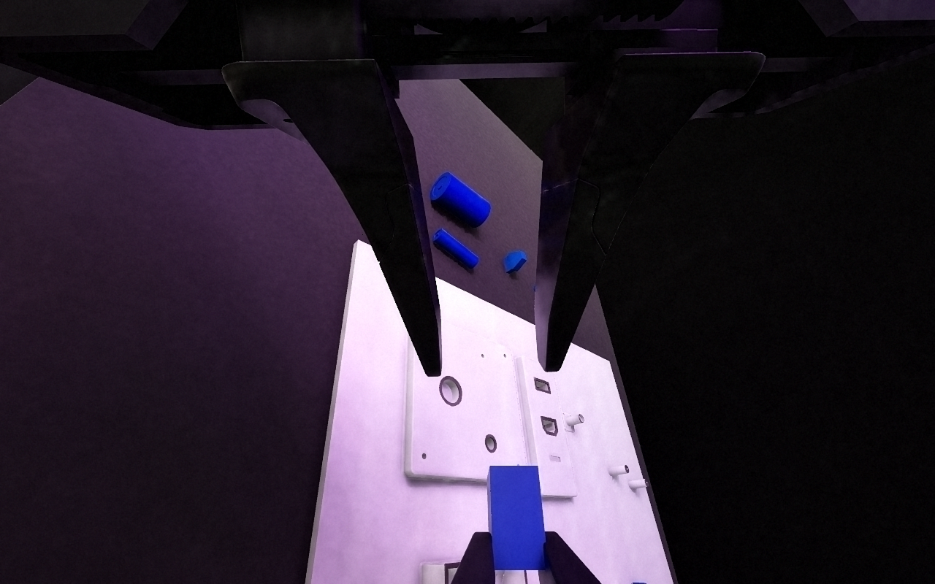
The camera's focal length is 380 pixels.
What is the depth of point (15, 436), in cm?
13.2
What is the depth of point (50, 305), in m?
0.153
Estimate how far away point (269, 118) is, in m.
0.080
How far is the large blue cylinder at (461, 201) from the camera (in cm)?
39.2
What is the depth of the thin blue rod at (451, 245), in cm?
38.0
